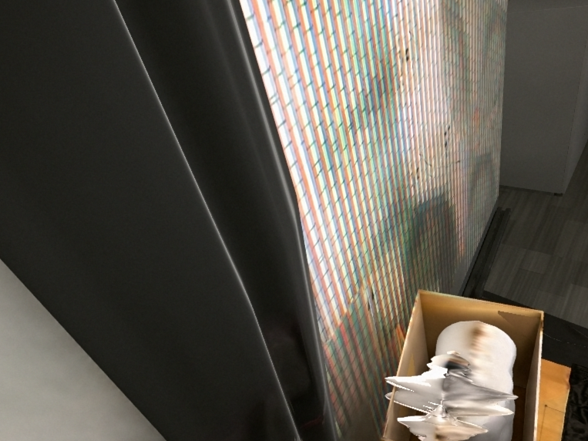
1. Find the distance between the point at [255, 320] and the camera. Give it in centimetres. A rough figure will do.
~61 centimetres.
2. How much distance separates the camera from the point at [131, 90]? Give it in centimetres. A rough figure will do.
~36 centimetres.
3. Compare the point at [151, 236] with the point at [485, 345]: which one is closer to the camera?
The point at [151, 236].
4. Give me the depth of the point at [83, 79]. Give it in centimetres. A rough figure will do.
~33 centimetres.
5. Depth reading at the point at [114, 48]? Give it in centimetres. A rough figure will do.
~34 centimetres.
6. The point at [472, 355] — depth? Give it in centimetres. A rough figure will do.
~91 centimetres.
